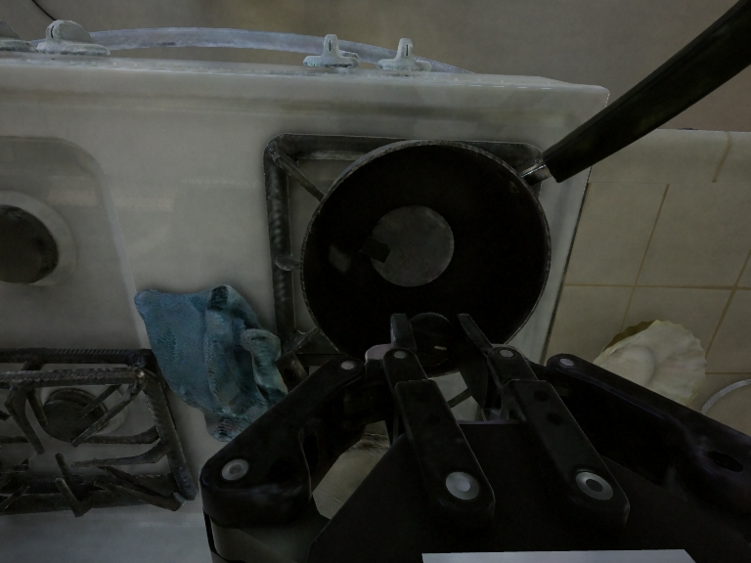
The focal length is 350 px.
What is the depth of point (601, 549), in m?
0.062
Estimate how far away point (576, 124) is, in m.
0.324
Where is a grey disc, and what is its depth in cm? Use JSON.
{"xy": [410, 253], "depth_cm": 33.5}
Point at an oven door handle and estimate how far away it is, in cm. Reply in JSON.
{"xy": [159, 34], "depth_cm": 41.8}
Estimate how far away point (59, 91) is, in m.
0.301
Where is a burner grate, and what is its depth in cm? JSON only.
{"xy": [123, 497], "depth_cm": 47.6}
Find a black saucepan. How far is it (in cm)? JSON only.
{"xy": [464, 178], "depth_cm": 31.3}
